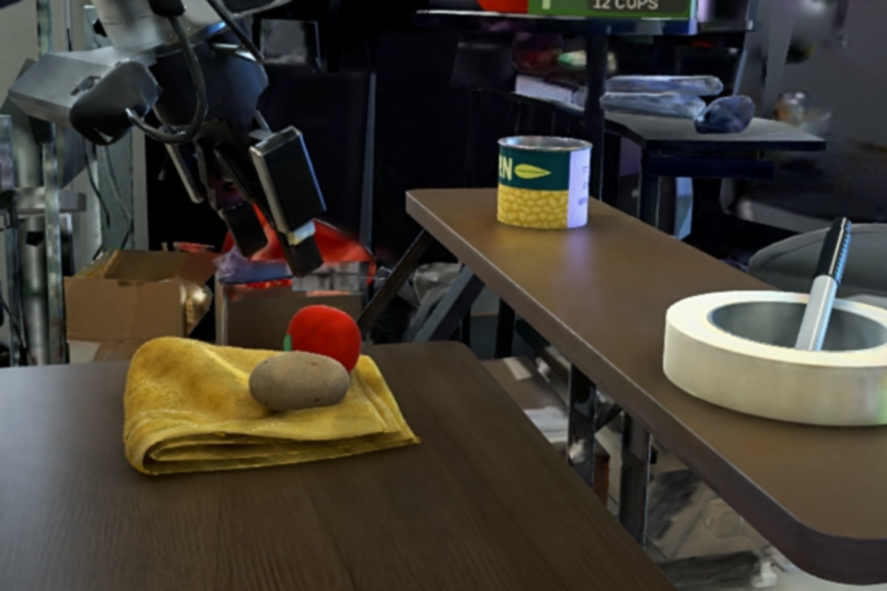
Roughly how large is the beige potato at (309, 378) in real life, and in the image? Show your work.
True size ~ 6.3 cm
Opposite edges: (248, 384), (347, 375)
Size in pixels = sqrt((347 - 248)**2 + (384 - 375)**2) = 99 px
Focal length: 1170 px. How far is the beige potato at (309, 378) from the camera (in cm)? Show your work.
Distance = focal length * true size / size in pixels = 1170 * 6.3 / 99 = 74.5 cm
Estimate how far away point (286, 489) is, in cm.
68.5
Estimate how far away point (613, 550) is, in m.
0.62
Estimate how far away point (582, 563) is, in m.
0.60
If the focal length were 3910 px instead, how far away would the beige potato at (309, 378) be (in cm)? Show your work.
Distance = focal length * true size / size in pixels = 3910 * 6.3 / 99 = 248.8 cm
